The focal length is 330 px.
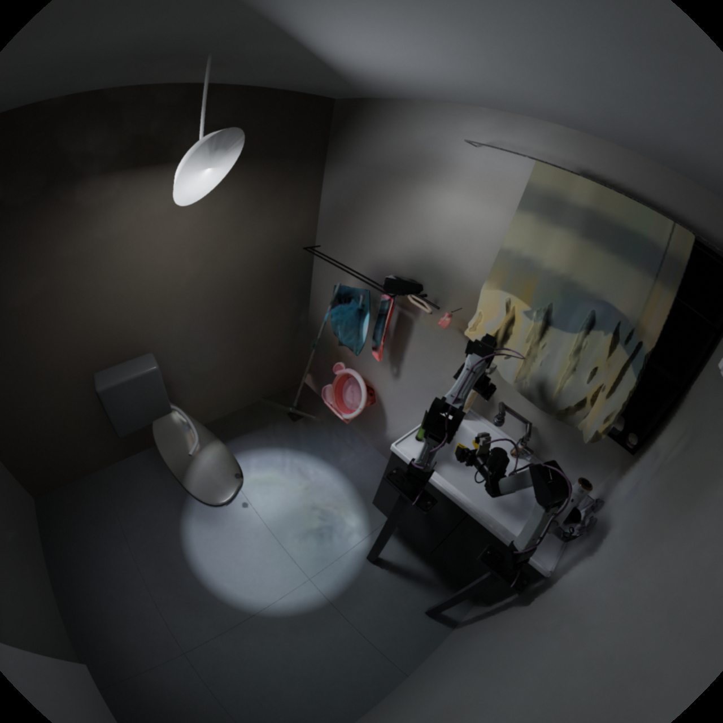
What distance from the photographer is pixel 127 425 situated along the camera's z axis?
1485 mm

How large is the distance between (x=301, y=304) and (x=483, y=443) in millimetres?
1575

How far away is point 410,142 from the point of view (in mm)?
1258

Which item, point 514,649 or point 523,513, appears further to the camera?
point 523,513

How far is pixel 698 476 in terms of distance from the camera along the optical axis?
1.345 feet

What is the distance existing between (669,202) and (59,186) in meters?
2.242

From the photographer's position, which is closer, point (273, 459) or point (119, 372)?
point (119, 372)

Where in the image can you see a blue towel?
(345, 304)

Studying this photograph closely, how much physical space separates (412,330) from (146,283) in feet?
4.537

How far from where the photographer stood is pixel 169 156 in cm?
109.2

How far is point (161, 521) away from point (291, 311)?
1592 mm

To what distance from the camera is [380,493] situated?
4.874ft

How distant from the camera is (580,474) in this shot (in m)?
1.166

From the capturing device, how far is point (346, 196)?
1.664 metres

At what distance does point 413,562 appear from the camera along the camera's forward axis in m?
1.606

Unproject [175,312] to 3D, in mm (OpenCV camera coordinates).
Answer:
(-1006, -265, 1570)

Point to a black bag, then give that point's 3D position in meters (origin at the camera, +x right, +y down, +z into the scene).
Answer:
[405, 283], at (0.209, -0.366, 1.508)

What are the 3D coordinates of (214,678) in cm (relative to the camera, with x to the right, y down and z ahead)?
(-68.3, 147.7, 90.1)

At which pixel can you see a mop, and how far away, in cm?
(313, 344), 198.2 cm

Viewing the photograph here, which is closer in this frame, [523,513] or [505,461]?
[505,461]

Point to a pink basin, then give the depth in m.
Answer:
(348,399), 2.092 m

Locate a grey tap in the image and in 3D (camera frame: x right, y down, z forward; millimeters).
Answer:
(496, 421), at (554, 247, 1252)
